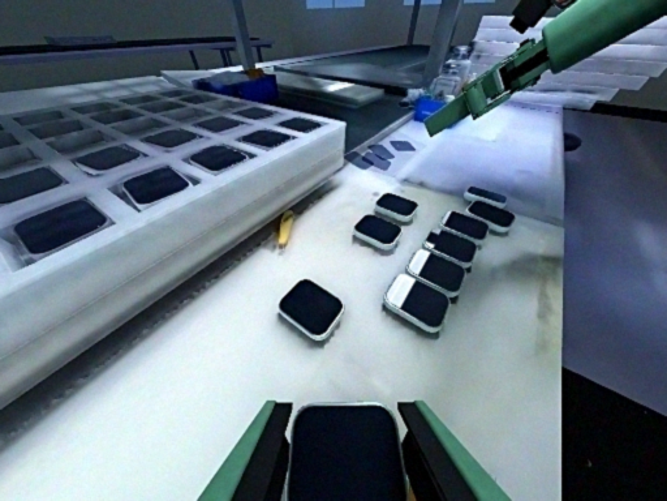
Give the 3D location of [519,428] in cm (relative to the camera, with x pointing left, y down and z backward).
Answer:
(-11.1, 10.6, -12.3)

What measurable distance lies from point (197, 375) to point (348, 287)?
128 millimetres

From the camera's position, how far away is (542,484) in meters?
0.11

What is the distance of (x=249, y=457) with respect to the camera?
0.06 meters

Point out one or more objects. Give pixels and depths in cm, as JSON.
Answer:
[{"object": "dark rounded square", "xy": [61, 226], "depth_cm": 12.1}, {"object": "tray", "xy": [50, 288], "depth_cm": 10.4}, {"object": "black-topped rounded block", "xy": [450, 282], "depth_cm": 17.7}]

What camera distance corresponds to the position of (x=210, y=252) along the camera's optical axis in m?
0.17

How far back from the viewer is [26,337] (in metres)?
0.10

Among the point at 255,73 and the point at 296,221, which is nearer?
the point at 296,221

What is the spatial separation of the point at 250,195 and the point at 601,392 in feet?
2.61

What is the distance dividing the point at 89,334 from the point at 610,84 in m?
1.05

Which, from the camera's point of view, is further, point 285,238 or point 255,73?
point 255,73

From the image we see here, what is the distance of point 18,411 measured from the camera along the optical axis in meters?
0.13

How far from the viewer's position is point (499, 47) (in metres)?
0.59

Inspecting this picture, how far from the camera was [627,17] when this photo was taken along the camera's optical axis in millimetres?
144

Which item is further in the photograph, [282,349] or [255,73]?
[255,73]

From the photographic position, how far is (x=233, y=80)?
0.49 m

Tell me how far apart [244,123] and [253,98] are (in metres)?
0.37

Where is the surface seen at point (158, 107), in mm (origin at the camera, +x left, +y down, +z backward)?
(259, -211, -305)
